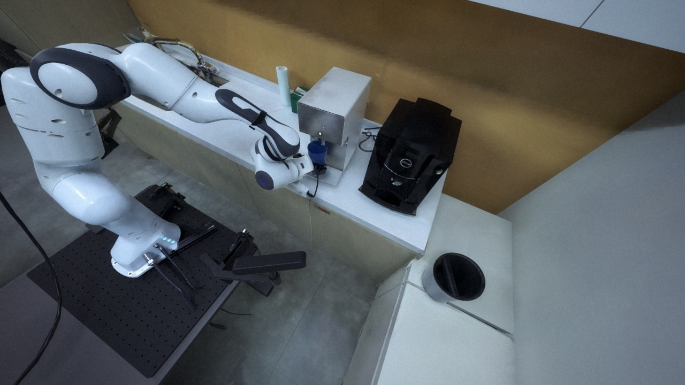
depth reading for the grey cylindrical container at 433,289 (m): 0.795
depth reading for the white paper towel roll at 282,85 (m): 1.189
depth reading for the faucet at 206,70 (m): 1.372
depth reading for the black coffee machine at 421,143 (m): 0.689
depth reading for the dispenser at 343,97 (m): 0.723
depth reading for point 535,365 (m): 0.673
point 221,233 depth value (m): 0.891
